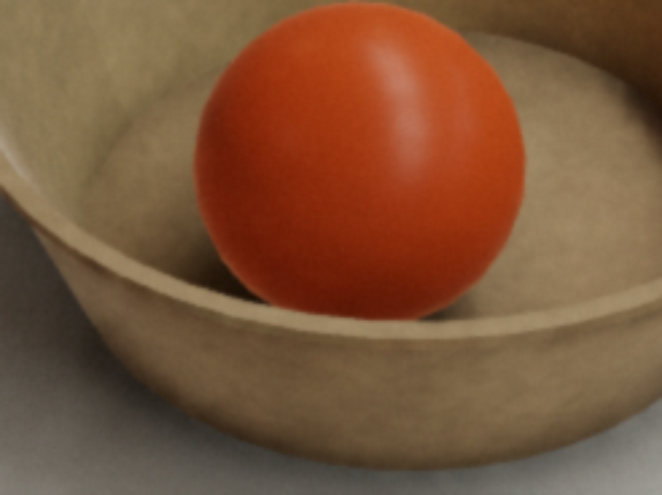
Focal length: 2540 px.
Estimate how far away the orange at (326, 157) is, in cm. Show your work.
Actual span ≈ 5.2 cm
Endpoints: (194, 146), (524, 174)
Span in the image = √((524 - 194)² + (174 - 146)²) = 331 px
Distance = focal length × actual span / span in the image = 2540 × 5.2 / 331 = 39.9 cm
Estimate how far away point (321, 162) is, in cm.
38.5
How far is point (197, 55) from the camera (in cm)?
46.8
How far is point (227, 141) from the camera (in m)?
0.40
